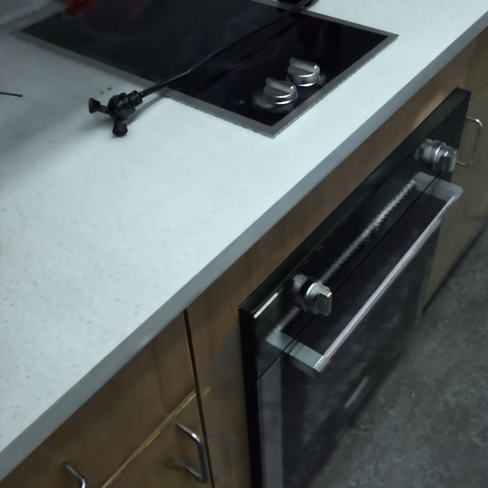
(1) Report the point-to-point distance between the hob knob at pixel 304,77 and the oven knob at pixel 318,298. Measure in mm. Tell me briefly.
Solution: Somewhere around 280mm.
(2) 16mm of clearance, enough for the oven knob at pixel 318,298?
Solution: no
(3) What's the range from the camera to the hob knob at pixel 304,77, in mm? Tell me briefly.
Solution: It's roughly 822mm from the lens.
